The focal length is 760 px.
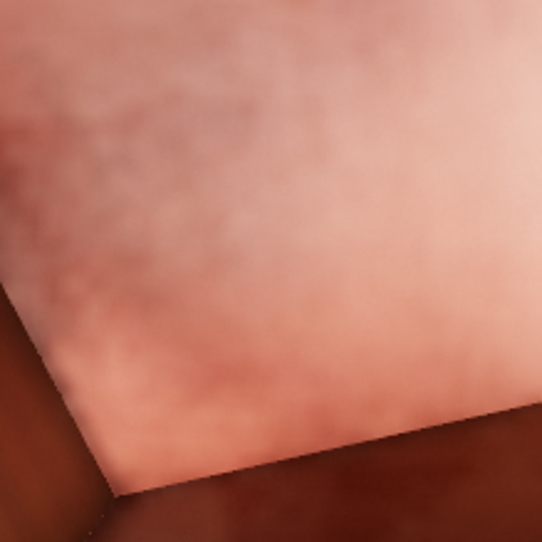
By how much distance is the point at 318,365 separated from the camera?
0.831 feet

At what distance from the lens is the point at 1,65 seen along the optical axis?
0.244m

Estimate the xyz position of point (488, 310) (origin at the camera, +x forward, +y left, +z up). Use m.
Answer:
(0.230, -0.068, -0.012)

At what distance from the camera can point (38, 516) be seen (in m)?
0.260

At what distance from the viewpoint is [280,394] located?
0.261 m

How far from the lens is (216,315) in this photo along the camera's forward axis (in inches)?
10.10

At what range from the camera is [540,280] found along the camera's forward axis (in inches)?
8.76

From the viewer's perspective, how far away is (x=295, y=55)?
0.717 feet

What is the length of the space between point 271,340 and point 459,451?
0.233ft

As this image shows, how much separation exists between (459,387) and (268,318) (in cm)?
6.6

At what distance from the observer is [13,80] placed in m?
0.245

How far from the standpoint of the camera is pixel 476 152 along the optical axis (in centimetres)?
21.4

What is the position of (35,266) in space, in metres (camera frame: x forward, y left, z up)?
(0.268, 0.078, 0.002)

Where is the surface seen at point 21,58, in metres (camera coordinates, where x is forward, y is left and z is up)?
(0.242, 0.074, 0.065)
